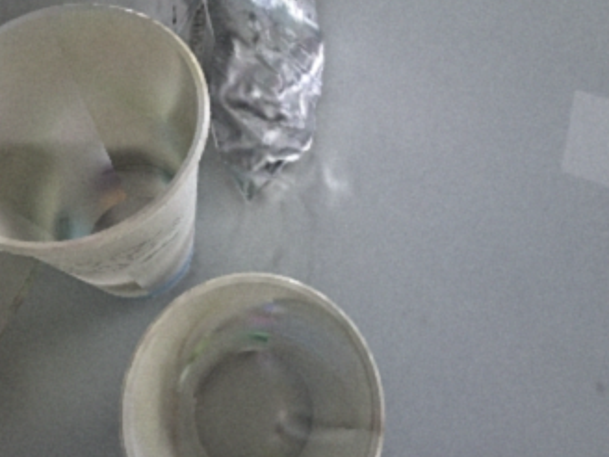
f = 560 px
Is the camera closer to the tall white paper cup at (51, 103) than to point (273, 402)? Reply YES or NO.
YES
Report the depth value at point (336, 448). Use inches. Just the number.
8.8
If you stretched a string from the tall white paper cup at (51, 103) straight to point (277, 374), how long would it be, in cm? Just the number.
16.0
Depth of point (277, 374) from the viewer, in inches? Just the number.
10.8
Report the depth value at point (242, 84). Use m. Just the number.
0.301
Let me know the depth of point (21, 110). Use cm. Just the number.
20.6
